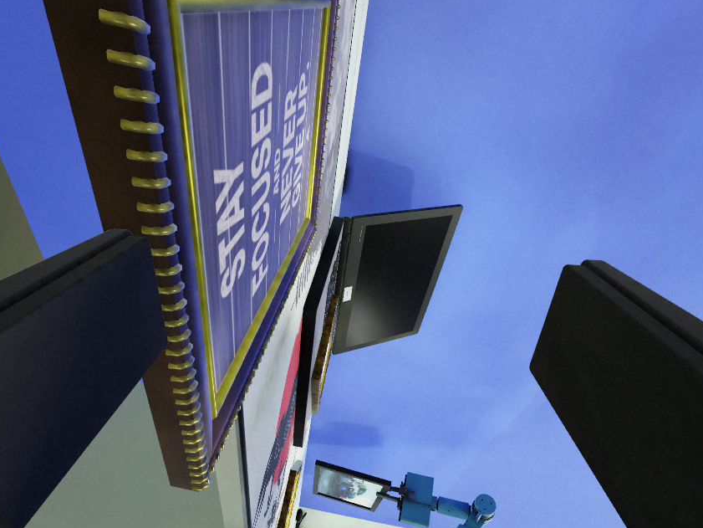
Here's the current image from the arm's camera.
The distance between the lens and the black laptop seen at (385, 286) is eighty-one centimetres.
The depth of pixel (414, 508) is one hundred ten centimetres.
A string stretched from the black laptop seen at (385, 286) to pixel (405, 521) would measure seventy-seven centimetres.
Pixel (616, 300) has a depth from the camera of six centimetres.
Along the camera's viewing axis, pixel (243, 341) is twenty centimetres out.
